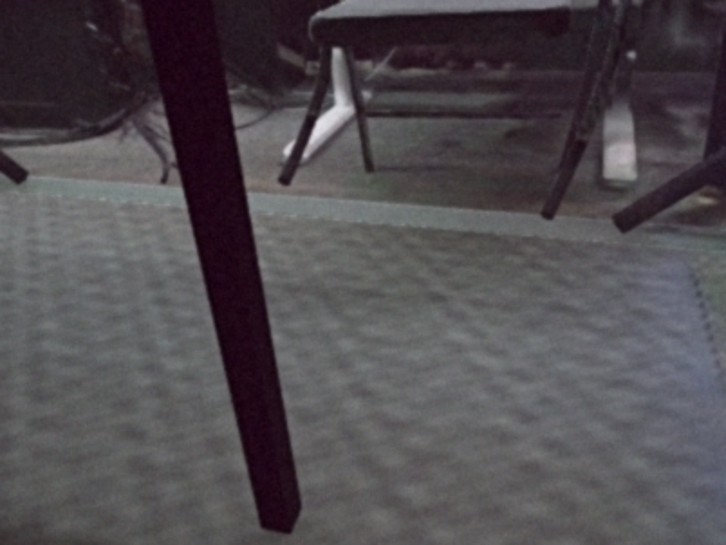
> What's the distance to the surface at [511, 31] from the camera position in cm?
About 80.8 centimetres
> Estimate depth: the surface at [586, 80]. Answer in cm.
About 113.7 centimetres
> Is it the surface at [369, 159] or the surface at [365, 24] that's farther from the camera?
The surface at [369, 159]
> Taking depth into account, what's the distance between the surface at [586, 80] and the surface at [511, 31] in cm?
About 39.6 centimetres
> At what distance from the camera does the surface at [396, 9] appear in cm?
About 85.9 centimetres
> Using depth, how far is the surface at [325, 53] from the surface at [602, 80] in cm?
About 42.2 centimetres
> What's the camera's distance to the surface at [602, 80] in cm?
About 91.1 centimetres
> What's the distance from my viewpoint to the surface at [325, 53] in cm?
About 96.1 centimetres
